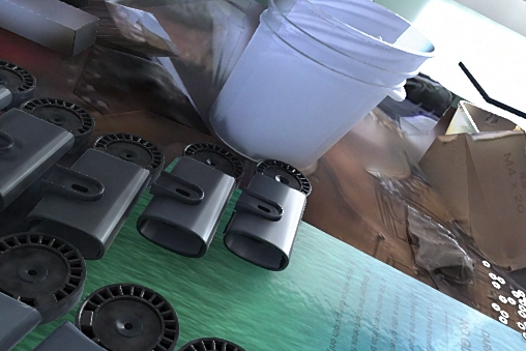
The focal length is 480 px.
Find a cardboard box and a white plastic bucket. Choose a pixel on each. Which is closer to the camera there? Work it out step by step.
Cardboard box: at (466, 172), depth ≈ 61.7 cm
White plastic bucket: at (332, 72), depth ≈ 45.5 cm
Compare the depths: 45.5 < 61.7
Answer: white plastic bucket
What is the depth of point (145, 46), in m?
0.601
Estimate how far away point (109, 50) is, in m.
0.622
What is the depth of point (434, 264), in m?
0.522
